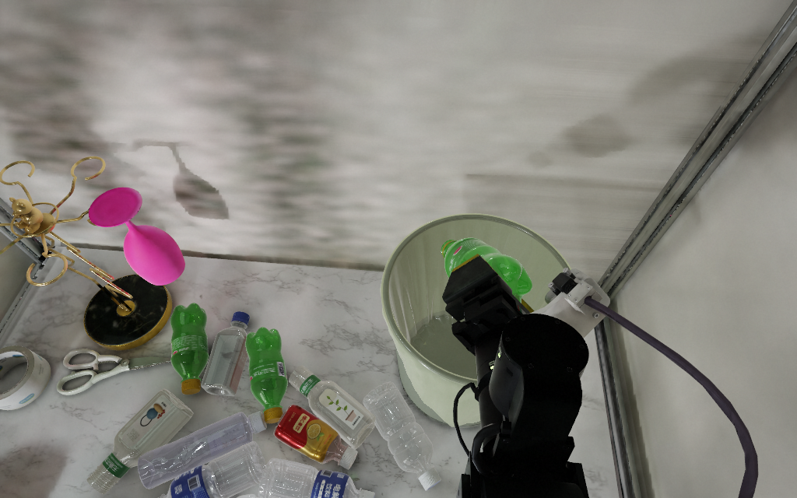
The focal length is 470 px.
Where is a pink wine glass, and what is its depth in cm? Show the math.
Pixel: (121, 206)
Endpoints: (103, 193), (177, 278)
Apparent size = √((177 − 103)² + (278 − 193)²) = 113 px
Actual size ≈ 17.8 cm
Distance = focal length × actual size / apparent size = 470 × 17.8 / 113 = 74.0 cm
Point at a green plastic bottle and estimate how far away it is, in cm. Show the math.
Pixel: (261, 345)
Endpoints: (262, 326), (272, 410)
Apparent size = √((272 − 262)² + (410 − 326)²) = 85 px
Actual size ≈ 14.6 cm
Distance = focal length × actual size / apparent size = 470 × 14.6 / 85 = 80.7 cm
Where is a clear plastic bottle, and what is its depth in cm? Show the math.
Pixel: (152, 418)
Endpoints: (121, 428), (145, 452)
Apparent size = √((145 − 121)² + (452 − 428)²) = 34 px
Actual size ≈ 5.6 cm
Distance = focal length × actual size / apparent size = 470 × 5.6 / 34 = 77.4 cm
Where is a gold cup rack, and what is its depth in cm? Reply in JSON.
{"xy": [124, 313], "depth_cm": 89.6}
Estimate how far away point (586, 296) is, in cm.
37.8
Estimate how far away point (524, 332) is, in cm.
32.5
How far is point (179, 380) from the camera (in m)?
0.85
